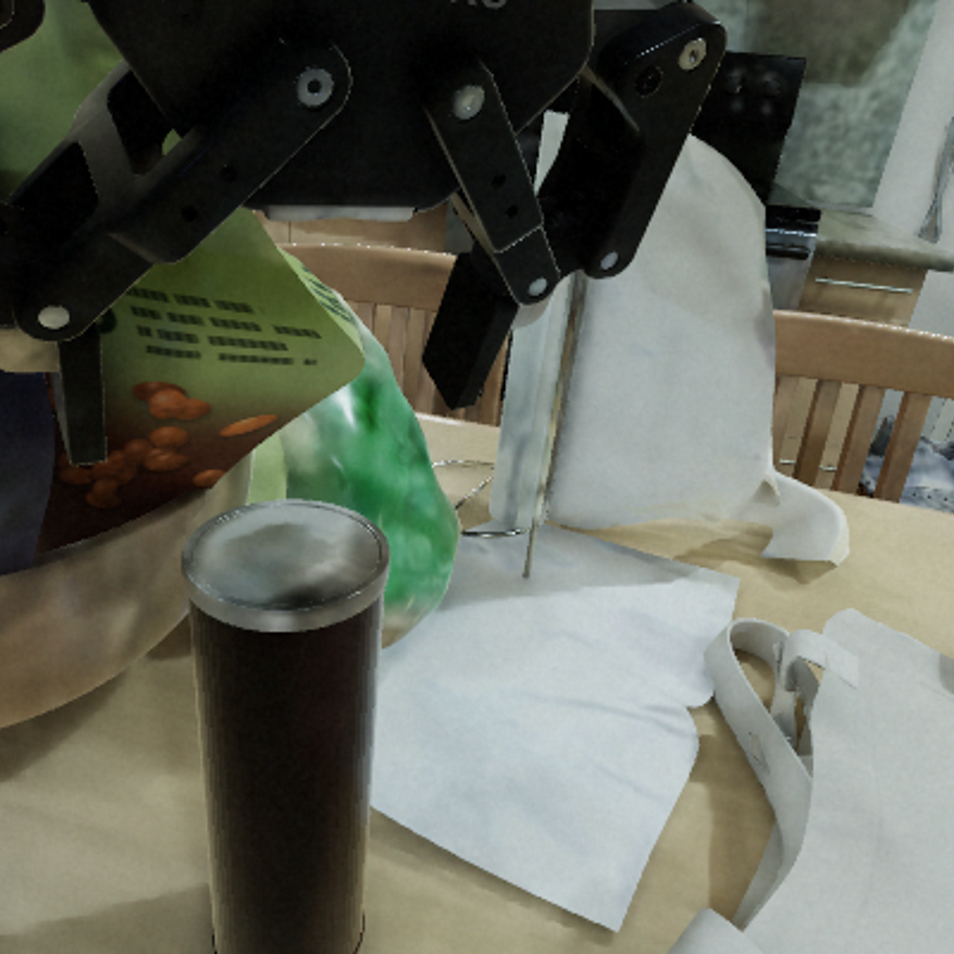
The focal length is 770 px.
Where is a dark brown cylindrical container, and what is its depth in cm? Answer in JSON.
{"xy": [308, 692], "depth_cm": 20.5}
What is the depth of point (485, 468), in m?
0.657
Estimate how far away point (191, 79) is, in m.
0.111
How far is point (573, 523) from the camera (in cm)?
57.7
